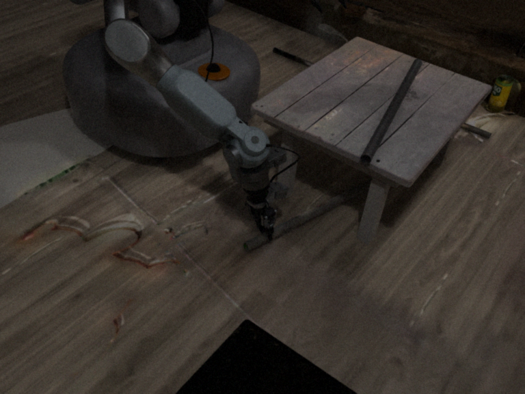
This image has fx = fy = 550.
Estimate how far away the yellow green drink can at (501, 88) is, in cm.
196.0
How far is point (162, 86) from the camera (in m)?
1.211
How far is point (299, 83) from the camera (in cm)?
155.8
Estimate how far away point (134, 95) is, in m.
1.509
